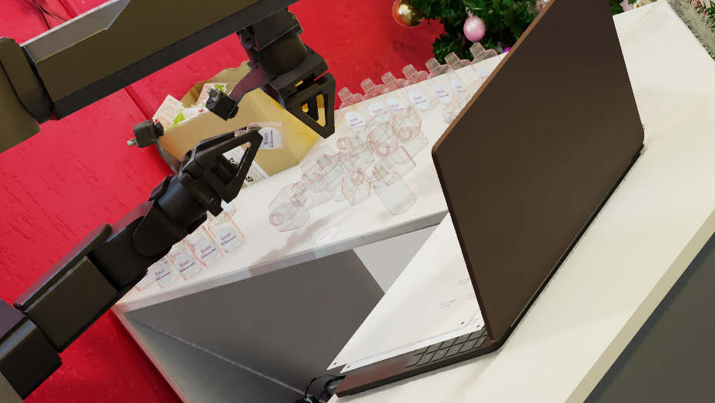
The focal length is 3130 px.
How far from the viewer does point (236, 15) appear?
3.251 metres

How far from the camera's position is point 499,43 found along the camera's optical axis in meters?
4.249

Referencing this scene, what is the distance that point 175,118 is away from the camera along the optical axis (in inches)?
164.51

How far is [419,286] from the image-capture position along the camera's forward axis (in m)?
3.354

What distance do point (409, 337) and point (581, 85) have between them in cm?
31.5

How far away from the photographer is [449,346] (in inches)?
124.25

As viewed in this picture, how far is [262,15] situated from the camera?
327.2 centimetres

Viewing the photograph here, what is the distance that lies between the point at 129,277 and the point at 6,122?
24.05 inches

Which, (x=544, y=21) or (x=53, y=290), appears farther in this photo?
(x=53, y=290)

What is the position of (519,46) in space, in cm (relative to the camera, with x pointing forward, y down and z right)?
(308.4, -15.2, 15.9)

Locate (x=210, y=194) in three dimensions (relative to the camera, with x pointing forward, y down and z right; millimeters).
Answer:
(3742, -8, -176)

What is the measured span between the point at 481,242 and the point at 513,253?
2.57 inches

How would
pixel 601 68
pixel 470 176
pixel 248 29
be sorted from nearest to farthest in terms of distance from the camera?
pixel 470 176, pixel 601 68, pixel 248 29

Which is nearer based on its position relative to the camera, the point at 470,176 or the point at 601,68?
the point at 470,176

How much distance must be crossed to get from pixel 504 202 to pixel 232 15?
37.5 cm

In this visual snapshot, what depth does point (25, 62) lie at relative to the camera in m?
3.196

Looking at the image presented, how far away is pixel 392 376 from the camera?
3.187 m
